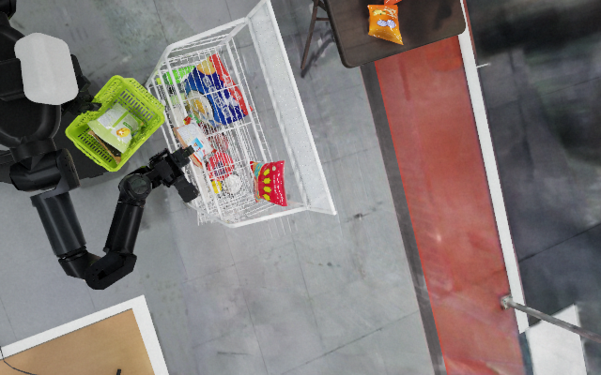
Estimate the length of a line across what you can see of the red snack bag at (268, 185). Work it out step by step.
Physical size ≈ 15.4 cm
Endpoints: (267, 163), (270, 202)
Size in pixels = sqrt((270 - 267)^2 + (202 - 163)^2) = 39 px
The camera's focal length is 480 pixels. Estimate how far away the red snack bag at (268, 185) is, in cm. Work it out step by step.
Distance = focal length * physical size / size in pixels = 480 * 15.4 / 39 = 189.5 cm
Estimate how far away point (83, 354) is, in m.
2.633
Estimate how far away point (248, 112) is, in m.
1.978
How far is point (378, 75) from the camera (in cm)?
321.0
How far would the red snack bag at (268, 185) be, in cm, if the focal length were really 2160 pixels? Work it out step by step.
Distance = focal length * physical size / size in pixels = 2160 * 15.4 / 39 = 852.9 cm
